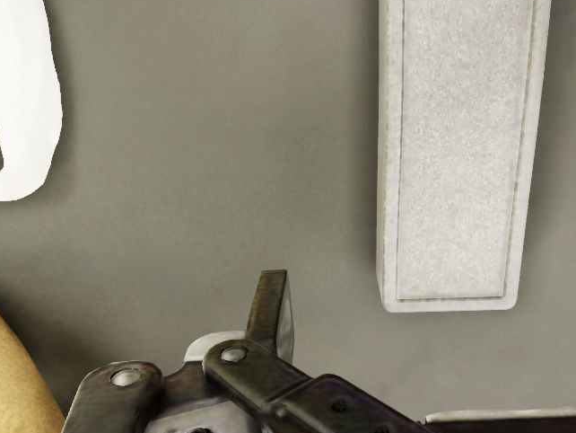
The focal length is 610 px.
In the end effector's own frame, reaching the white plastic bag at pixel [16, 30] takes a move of 133 mm to the left, 59 mm up and 64 mm forward.
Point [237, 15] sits 117 mm from the gripper's fingertips.
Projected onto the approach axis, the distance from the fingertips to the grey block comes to 48 mm.
